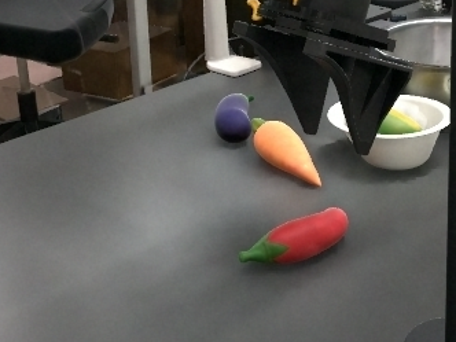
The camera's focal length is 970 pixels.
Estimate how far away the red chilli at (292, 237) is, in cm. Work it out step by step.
True span ≈ 3.2 cm
Edges: (287, 222), (300, 260)
Span in the image = √((300 − 287)² + (260 − 222)²) = 40 px
Depth = focal length × true span / span in the image = 970 × 3.2 / 40 = 77.6 cm
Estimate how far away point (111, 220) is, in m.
0.882
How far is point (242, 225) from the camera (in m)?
0.862
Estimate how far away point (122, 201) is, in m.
0.918
